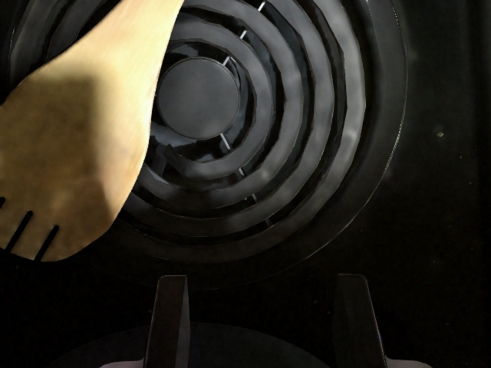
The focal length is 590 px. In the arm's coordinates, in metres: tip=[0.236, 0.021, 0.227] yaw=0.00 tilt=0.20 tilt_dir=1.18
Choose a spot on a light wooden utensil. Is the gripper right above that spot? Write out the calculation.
Light wooden utensil: at (93, 91)
Spot straight below the gripper: (231, 147)
Gap right in the picture ≈ -0.058 m
Gap up in the picture ≈ 0.038 m
Picture right, in the arm's axes = (cos(yaw), sin(yaw)) = (cos(0.00), sin(0.00)) = (1.000, 0.000)
Picture up, in the arm's axes = (-sin(yaw), cos(yaw)) = (0.000, 1.000)
Move = gap right * picture right + gap up * picture up = -0.058 * (1.000, 0.000) + 0.038 * (0.000, 1.000) = (-0.058, 0.038) m
Goal = tip + move = (0.236, 0.021) + (-0.058, 0.038) = (0.178, 0.059) m
Distance to move = sqrt((-0.058)^2 + 0.038^2) = 0.069 m
Lined up (within 0.02 m)? 0.069 >= 0.02, so no
